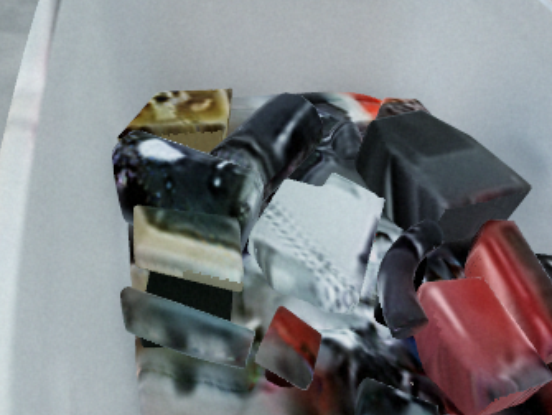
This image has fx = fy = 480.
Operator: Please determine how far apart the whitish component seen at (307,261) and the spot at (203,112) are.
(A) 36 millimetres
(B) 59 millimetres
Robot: (B) 59 millimetres
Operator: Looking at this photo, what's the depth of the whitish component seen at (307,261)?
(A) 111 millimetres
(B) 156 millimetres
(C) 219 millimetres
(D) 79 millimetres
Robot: (A) 111 millimetres
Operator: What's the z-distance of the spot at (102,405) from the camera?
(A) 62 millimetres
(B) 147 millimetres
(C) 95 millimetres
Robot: (A) 62 millimetres
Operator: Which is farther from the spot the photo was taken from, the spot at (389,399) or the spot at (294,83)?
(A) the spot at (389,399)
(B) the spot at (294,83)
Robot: (B) the spot at (294,83)
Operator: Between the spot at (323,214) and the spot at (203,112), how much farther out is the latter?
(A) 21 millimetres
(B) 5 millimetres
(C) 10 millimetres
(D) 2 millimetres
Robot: (A) 21 millimetres
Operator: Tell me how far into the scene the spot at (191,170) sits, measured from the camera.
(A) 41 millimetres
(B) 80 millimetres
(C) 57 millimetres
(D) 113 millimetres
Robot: (D) 113 millimetres
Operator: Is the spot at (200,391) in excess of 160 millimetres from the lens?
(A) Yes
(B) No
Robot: (B) No
